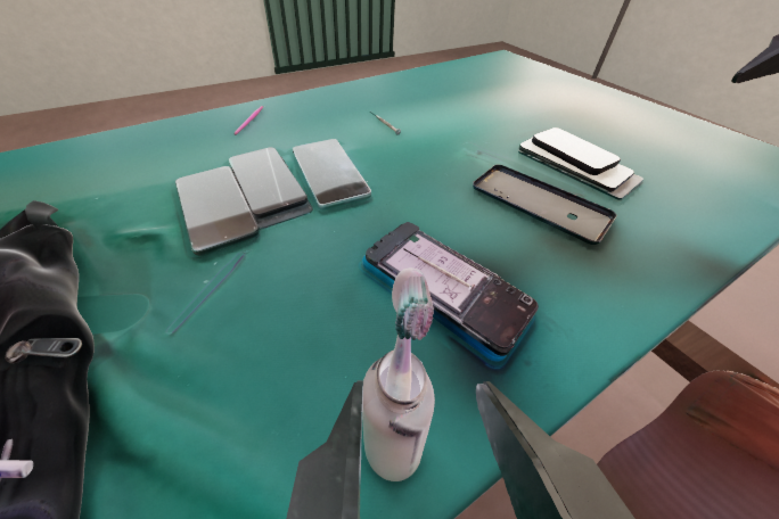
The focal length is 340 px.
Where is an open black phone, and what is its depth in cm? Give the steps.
Position in the image: (489, 316)
Edge pixels: (395, 246), (522, 331)
Size in pixels = √((522 − 395)² + (331 − 246)²) = 153 px
True size ≈ 14.6 cm
Distance from the camera = focal length × true size ÷ size in pixels = 340 × 14.6 ÷ 153 = 32.4 cm
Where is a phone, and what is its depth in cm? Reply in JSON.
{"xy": [216, 195], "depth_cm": 46.1}
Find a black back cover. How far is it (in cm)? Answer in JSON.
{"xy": [540, 205], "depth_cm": 46.3}
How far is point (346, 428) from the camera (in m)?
0.08
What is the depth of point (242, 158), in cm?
52.9
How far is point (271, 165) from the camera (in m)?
0.52
